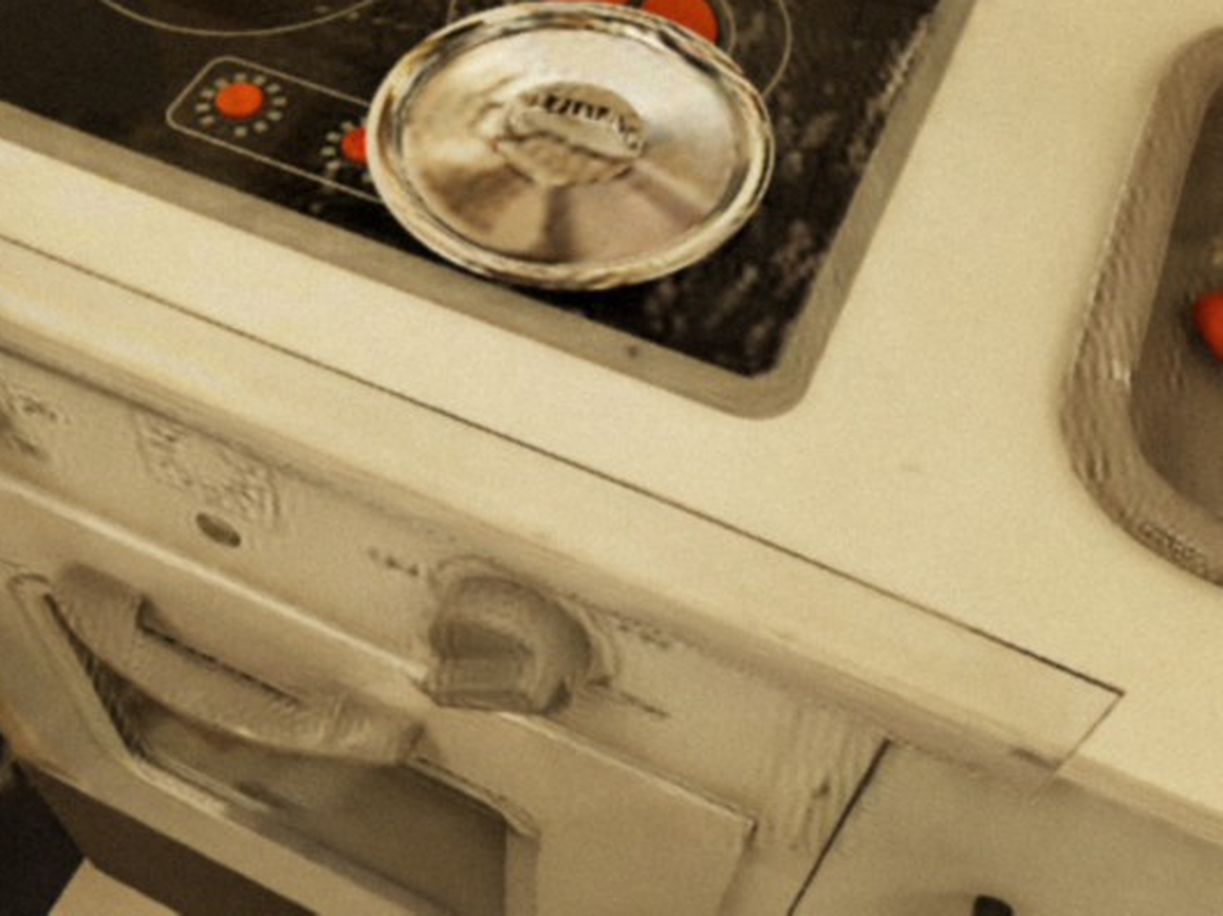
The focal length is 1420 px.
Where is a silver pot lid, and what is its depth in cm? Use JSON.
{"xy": [676, 137], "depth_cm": 34.8}
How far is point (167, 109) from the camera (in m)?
0.359
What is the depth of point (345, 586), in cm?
37.7
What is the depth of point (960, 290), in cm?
32.7
